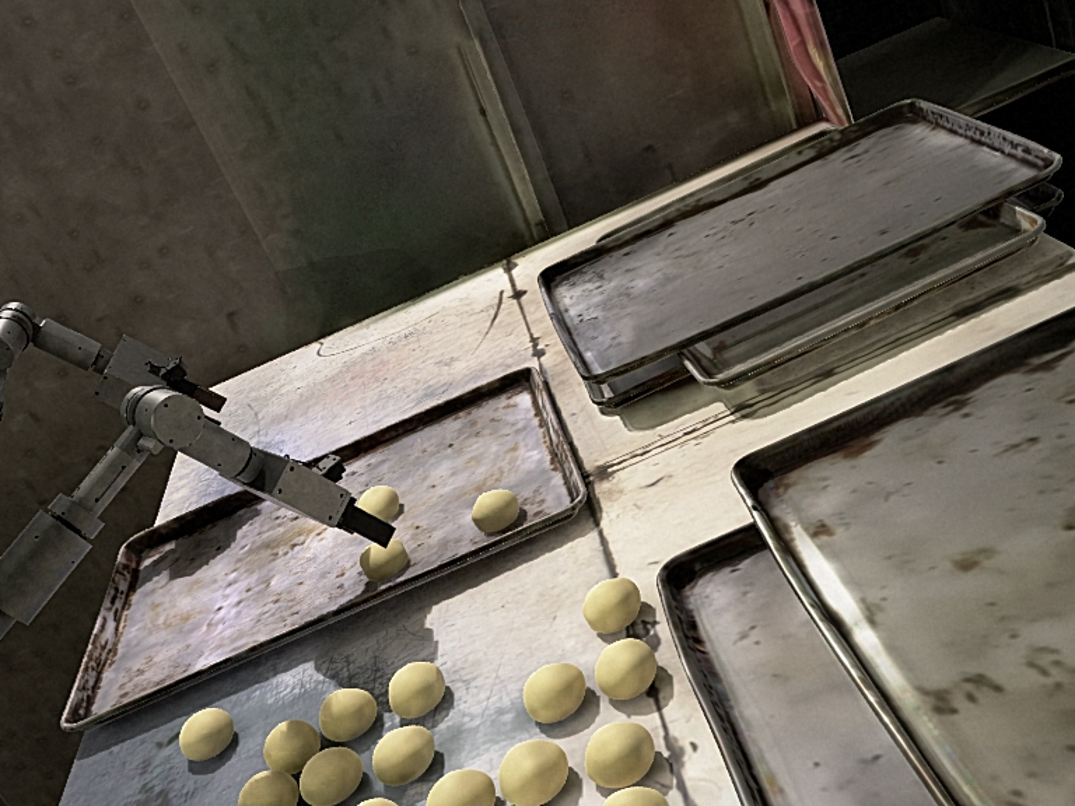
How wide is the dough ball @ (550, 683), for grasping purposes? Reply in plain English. The real-world width of the dough ball @ (550, 683) is close to 60 millimetres.
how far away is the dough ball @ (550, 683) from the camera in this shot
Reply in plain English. The camera is separated from the dough ball @ (550, 683) by 1066 millimetres.
